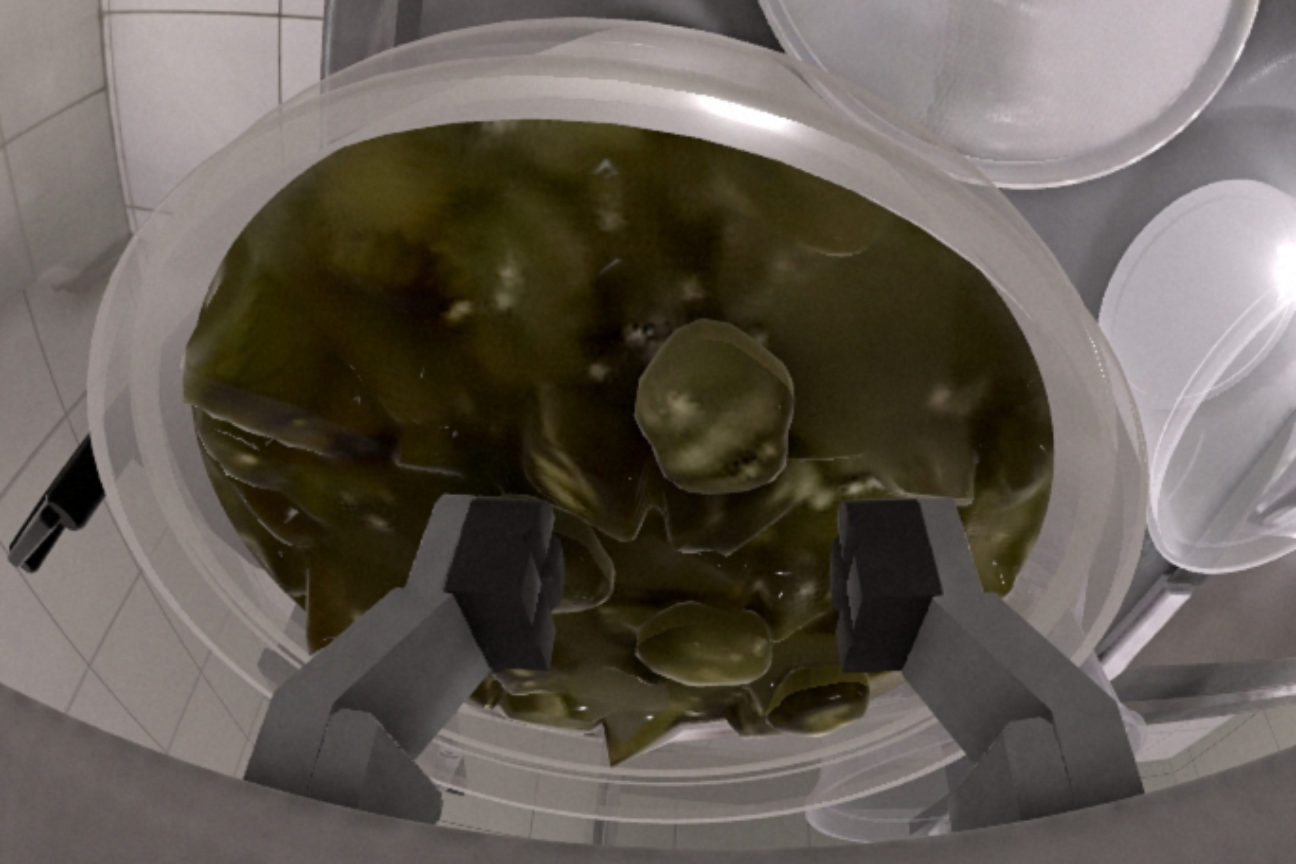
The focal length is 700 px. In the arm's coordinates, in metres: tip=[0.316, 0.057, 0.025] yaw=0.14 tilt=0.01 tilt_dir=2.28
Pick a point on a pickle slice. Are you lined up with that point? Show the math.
Pickle slice: pixel (730, 414)
Going straight down, the gripper lands at: (697, 463)
Gap right in the picture ≈ 0.005 m
Gap up in the picture ≈ 0.009 m
Picture right, in the arm's axes = (cos(yaw), sin(yaw)) = (cos(0.14), sin(0.14)) = (0.990, 0.140)
Picture up, in the arm's axes = (-sin(yaw), cos(yaw)) = (-0.140, 0.990)
Move = gap right · picture right + gap up · picture up = 0.005 · (0.990, 0.140) + 0.009 · (-0.140, 0.990) = (0.004, 0.010) m
Target = tip + move = (0.316, 0.057) + (0.004, 0.010) = (0.320, 0.067) m
Length of the move = √(0.004² + 0.010²) = 0.011 m
Lined up (within 0.02 m)? 0.011 < 0.02, so yes
